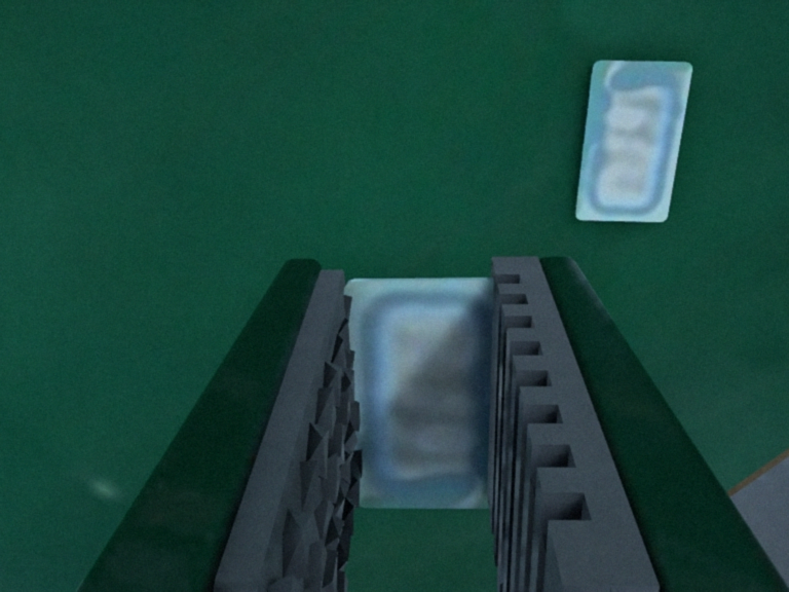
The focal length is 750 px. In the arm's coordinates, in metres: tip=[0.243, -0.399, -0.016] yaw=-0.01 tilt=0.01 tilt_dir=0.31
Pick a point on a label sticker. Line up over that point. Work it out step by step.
Label sticker: at (639, 158)
Where the gripper would land: (424, 202)
Gap right in the picture ≈ 0.033 m
Gap up in the picture ≈ 0.006 m
Picture right, in the arm's axes = (cos(yaw), sin(yaw)) = (cos(-0.01), sin(-0.01)) = (1.000, -0.010)
Picture up, in the arm's axes = (-sin(yaw), cos(yaw)) = (0.010, 1.000)
Move = gap right × picture right + gap up × picture up = 0.033 × (1.000, -0.010) + 0.006 × (0.010, 1.000) = (0.033, 0.006) m
Goal = tip + move = (0.243, -0.399) + (0.033, 0.006) = (0.276, -0.393) m
Length of the move = √(0.033² + 0.006²) = 0.034 m
Lined up already (within 0.02 m)? 0.034 ≥ 0.02, so no
